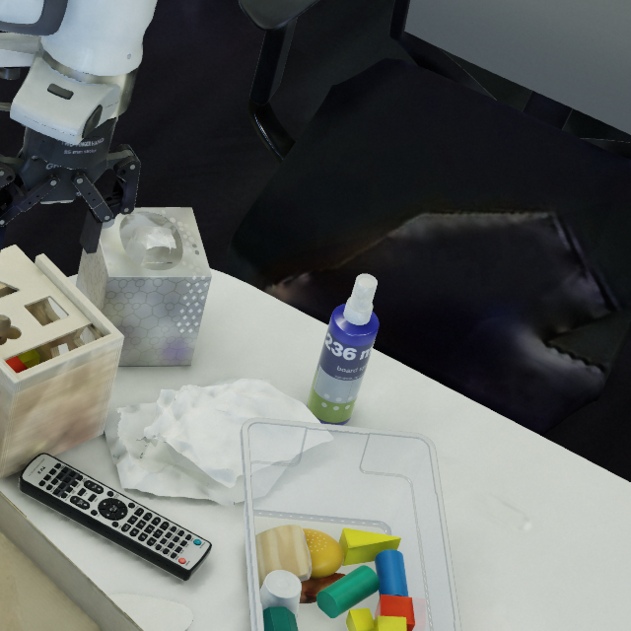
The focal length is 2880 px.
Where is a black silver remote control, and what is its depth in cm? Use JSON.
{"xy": [61, 476], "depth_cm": 290.8}
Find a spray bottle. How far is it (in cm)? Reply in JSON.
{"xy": [338, 381], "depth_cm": 300.7}
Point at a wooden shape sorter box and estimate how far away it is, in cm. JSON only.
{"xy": [63, 399], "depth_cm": 290.2}
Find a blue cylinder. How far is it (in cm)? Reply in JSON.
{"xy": [385, 565], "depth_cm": 288.2}
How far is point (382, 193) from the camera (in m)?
3.634
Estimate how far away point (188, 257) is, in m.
3.018
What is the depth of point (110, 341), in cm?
289.0
